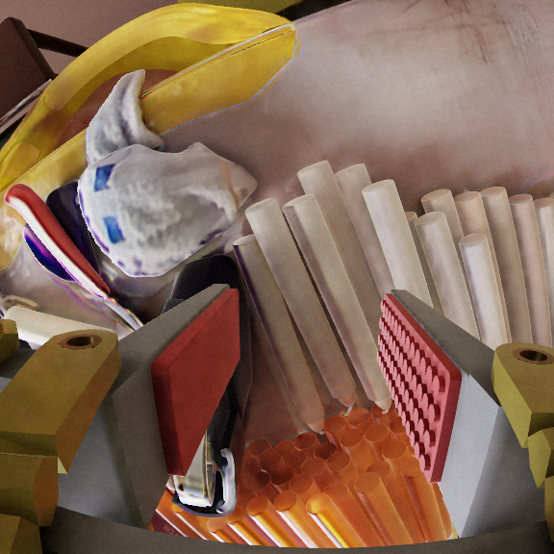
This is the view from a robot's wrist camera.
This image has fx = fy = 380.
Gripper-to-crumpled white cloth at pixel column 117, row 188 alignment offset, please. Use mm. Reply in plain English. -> 122 millimetres to the left and 51 millimetres up should do it.
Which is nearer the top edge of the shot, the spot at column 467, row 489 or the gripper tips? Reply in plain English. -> The gripper tips are nearer the top of the shot than the spot at column 467, row 489.
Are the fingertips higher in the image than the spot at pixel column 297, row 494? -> Yes.
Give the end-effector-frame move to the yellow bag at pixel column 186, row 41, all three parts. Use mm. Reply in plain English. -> It needs 126 millimetres to the left, 207 millimetres up and 248 millimetres forward.
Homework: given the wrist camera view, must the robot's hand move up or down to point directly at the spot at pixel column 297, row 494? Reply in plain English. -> Down, toward the spot at pixel column 297, row 494.
